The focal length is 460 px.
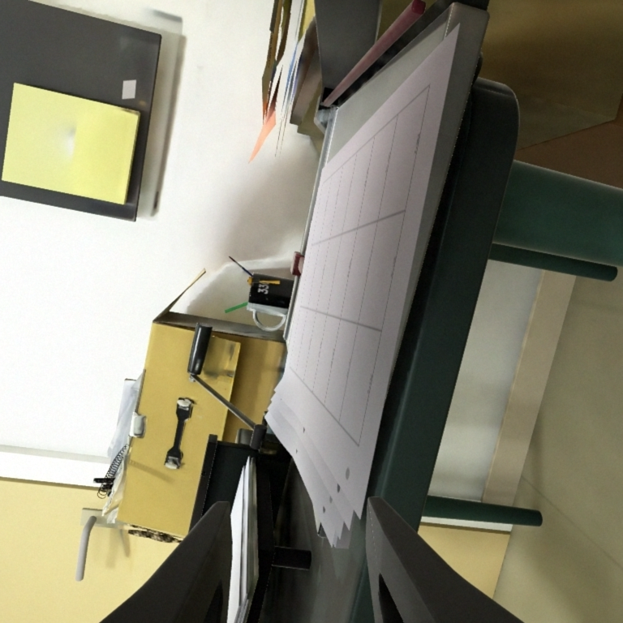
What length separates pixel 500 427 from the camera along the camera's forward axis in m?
1.258

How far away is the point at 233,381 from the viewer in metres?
0.880

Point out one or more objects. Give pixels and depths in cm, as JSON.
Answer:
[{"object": "white paper", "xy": [246, 529], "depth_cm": 47.6}]

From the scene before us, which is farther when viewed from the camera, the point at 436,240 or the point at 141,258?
the point at 141,258

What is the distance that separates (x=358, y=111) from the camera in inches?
18.07

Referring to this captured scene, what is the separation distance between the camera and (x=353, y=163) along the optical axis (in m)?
0.332

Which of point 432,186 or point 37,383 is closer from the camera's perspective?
point 432,186

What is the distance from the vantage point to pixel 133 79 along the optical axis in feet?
3.170

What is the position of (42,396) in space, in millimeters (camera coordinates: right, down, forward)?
(-633, 200, 1094)

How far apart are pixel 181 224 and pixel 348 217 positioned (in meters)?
0.828

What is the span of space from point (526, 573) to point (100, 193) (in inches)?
54.13

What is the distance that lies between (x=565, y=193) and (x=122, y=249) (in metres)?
0.951

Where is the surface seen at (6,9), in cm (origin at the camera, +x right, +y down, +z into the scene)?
(-60.2, -59.6, 91.6)

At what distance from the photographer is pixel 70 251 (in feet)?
3.441

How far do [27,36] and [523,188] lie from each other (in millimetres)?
1040

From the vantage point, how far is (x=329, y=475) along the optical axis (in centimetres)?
27.2

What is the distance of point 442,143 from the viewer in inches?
10.36

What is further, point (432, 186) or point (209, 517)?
point (432, 186)
